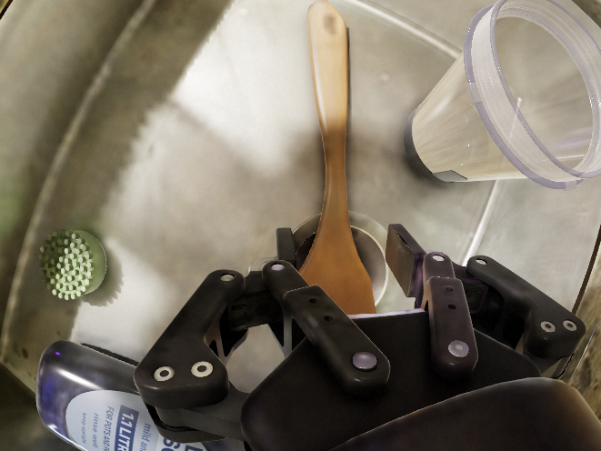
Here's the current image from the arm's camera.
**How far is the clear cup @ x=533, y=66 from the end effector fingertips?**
17.4 cm

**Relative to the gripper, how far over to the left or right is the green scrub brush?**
20.6 cm to the left

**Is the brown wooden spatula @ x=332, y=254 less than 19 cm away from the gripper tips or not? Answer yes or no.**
Yes

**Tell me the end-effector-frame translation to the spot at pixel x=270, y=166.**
3.6 cm to the left / 1.4 cm up / 11.0 cm forward

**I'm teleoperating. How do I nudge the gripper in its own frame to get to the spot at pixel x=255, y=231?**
4.8 cm to the left / 3.5 cm down / 9.1 cm forward

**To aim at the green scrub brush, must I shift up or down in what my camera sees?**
Down

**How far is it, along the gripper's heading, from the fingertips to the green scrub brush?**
6.5 cm

